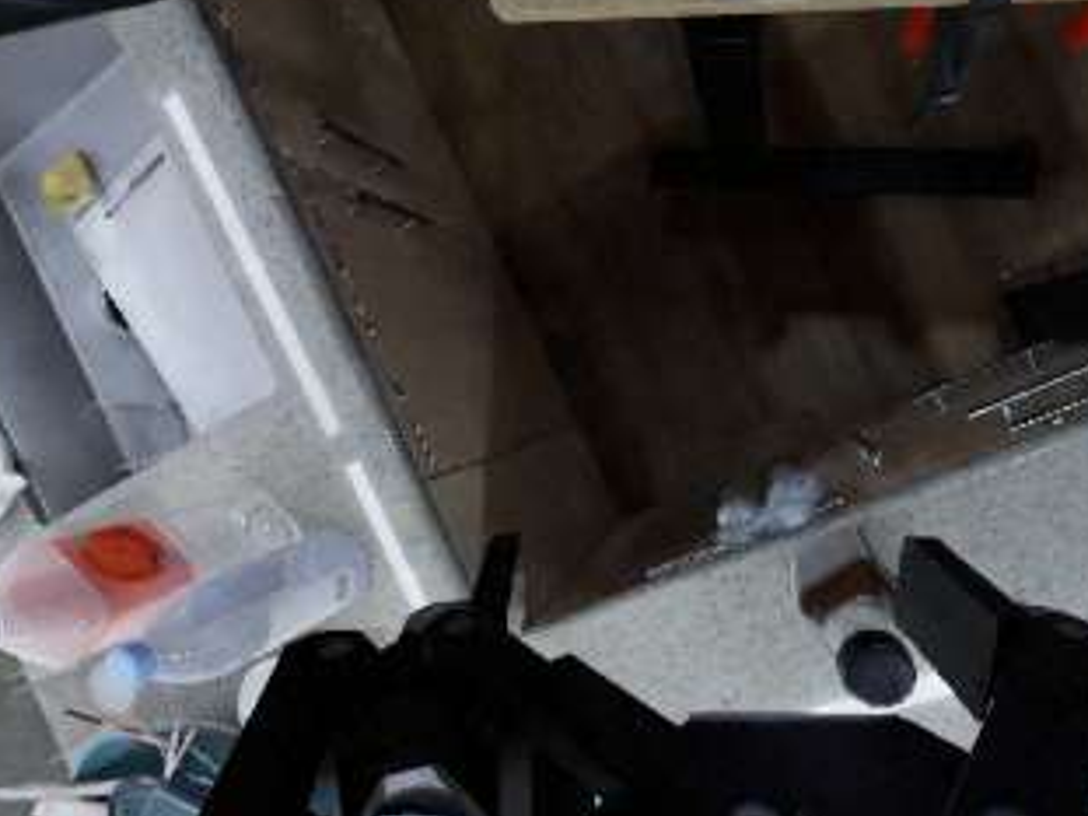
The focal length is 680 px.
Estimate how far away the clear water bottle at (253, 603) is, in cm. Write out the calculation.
True span ≈ 7.7 cm
Opposite edges: (236, 564), (273, 647)
Span in pixels = sqrt((273 - 236)^2 + (647 - 564)^2) = 91 px
Distance = focal length * true span / span in pixels = 680 * 7.7 / 91 = 57.5 cm
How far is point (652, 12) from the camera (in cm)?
52.6
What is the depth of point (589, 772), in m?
0.078
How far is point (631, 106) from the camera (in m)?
1.406
